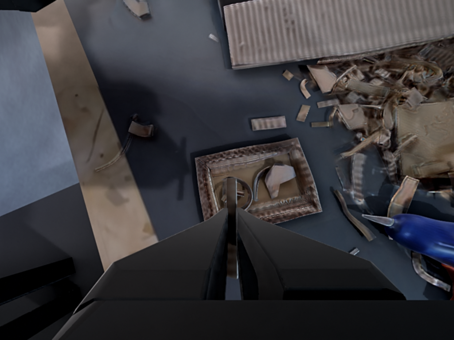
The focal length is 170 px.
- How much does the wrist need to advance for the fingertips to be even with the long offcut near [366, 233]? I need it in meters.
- Around 0.030 meters forward.
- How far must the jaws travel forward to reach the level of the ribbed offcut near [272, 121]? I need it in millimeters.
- 84 millimeters more.
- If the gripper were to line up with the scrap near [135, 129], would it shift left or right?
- It's left for the scrap near [135, 129].
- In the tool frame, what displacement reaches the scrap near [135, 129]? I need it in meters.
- Move 0.089 meters left, 0.047 meters up and 0.077 meters forward.
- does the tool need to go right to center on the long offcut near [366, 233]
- yep
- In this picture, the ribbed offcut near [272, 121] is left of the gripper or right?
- Right, as far as I can tell.
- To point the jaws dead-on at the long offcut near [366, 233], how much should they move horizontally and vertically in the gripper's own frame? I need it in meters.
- The sideways and vertical offset from the gripper's axis to the long offcut near [366, 233] is 0.113 meters right and 0.035 meters down.
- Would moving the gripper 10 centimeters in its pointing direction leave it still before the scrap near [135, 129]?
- nope
